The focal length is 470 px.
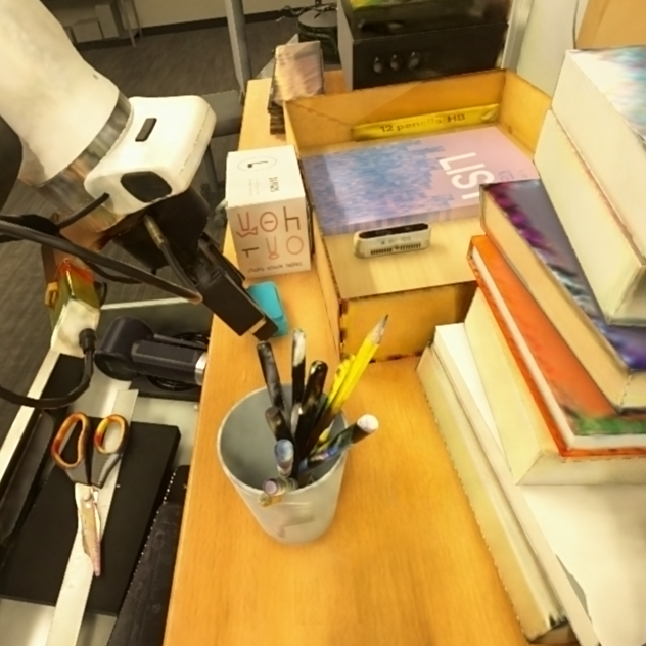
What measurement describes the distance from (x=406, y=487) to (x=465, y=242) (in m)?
0.32

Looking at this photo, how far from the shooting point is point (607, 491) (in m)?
0.28

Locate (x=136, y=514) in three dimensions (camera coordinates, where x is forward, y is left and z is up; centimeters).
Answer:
(45.8, 19.3, -19.8)

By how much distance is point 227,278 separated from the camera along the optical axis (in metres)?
0.35

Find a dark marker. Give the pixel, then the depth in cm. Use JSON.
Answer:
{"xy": [304, 422], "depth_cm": 27.8}

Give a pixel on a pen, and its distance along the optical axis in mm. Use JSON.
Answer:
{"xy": [369, 423], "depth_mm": 229}

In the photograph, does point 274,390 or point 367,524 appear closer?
point 274,390

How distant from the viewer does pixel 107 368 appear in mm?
622

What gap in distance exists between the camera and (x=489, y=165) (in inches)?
26.27

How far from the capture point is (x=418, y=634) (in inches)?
10.76

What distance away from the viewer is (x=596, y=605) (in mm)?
234

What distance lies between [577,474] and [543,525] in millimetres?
35

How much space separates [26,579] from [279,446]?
1.244 ft

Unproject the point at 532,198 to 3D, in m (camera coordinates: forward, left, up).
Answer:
(0.293, -0.119, 0.070)

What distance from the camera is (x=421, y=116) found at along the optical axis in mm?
795

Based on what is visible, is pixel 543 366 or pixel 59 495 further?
pixel 59 495

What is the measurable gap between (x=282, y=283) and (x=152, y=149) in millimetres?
265

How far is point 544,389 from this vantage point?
0.780 feet

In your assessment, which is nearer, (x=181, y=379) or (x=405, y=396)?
(x=405, y=396)
